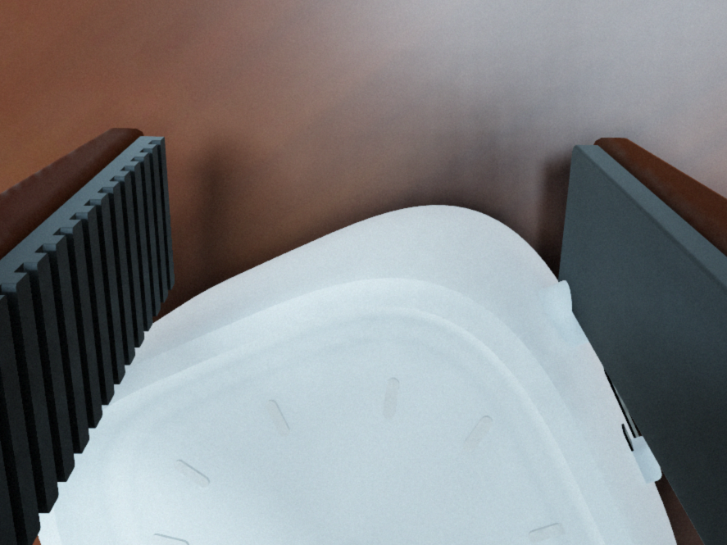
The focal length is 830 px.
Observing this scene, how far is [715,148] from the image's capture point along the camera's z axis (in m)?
0.12

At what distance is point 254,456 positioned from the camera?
0.12m

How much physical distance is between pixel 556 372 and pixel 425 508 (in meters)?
0.03

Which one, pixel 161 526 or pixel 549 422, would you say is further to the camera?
pixel 161 526

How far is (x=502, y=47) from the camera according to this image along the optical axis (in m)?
0.13

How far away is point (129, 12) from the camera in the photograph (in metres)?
0.14

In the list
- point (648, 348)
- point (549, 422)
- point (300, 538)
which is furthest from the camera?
point (300, 538)

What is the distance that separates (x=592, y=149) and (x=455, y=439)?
0.04 metres

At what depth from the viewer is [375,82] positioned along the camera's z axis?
0.13 meters

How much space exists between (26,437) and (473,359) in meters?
0.06

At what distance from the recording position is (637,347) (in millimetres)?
81

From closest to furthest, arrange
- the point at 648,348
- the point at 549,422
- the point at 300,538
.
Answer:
the point at 648,348 → the point at 549,422 → the point at 300,538

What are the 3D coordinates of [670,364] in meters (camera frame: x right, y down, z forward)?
(0.027, 0.008, 0.072)

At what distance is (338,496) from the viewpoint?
11.7 centimetres

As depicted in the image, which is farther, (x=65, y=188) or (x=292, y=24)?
(x=292, y=24)

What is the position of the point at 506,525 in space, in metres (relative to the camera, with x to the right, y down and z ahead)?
(0.019, 0.034, 0.112)

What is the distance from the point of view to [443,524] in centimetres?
11.4

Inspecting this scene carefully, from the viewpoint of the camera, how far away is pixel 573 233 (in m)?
0.11

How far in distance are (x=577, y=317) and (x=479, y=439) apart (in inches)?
0.83

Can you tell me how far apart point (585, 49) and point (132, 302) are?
0.08 meters

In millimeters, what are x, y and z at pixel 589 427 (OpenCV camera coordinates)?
(27, 19, 99)

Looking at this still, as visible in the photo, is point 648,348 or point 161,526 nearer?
point 648,348

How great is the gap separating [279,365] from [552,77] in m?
0.06
